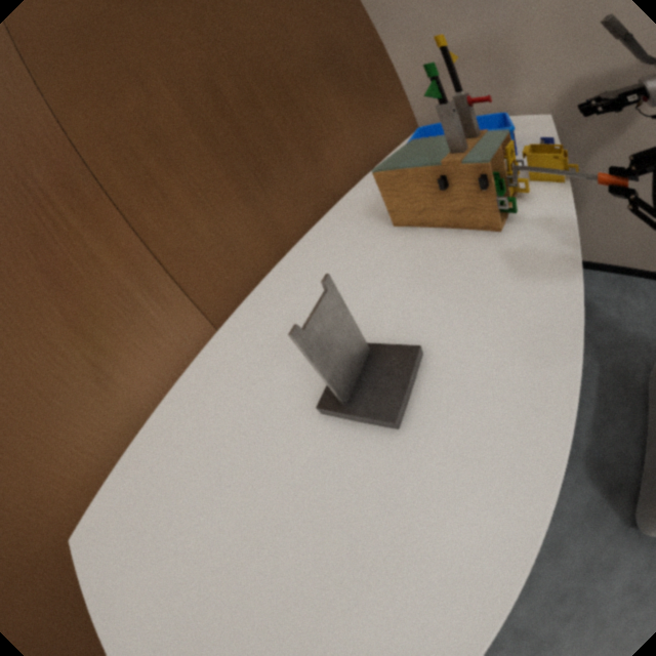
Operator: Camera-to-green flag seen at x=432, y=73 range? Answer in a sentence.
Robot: From where the picture was taken, the green flag seen at x=432, y=73 is about 0.262 metres away.
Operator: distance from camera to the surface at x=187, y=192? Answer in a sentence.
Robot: The camera is separated from the surface at x=187, y=192 by 0.412 metres.
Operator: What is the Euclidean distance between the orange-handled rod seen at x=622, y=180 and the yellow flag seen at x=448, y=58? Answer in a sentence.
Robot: The Euclidean distance from the orange-handled rod seen at x=622, y=180 to the yellow flag seen at x=448, y=58 measures 0.276 metres.
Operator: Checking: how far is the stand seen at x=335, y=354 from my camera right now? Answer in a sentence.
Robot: The range from the camera to the stand seen at x=335, y=354 is 0.250 metres.
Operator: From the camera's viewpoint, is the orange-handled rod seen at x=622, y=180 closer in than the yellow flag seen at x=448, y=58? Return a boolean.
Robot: True
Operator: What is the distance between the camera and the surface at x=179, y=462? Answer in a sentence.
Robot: The picture puts the surface at x=179, y=462 at a depth of 0.318 metres.
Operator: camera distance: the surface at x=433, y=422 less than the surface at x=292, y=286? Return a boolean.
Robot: True
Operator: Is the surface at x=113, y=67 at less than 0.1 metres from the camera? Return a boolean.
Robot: False
